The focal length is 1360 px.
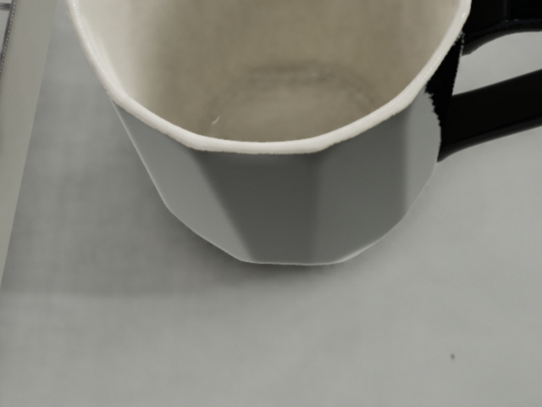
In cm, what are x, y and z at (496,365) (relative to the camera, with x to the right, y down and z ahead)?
(5.9, 4.3, 35.8)

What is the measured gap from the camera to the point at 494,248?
1.213ft

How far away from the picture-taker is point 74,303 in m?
0.373

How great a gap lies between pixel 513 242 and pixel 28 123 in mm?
134

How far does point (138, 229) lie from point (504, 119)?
0.109m

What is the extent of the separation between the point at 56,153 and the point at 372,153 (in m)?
0.138

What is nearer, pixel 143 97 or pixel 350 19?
pixel 143 97

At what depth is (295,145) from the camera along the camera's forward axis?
0.262m

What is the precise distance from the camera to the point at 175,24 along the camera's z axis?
346 mm

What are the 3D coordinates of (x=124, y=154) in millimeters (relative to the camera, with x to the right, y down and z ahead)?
(-42, -14, 388)

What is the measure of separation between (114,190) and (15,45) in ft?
0.244

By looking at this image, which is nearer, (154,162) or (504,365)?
(154,162)

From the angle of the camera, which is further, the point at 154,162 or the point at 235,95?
the point at 235,95

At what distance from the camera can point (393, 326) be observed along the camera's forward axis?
1.195 ft

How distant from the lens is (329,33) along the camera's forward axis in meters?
0.370

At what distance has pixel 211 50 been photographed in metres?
0.367

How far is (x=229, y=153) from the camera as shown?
265 mm
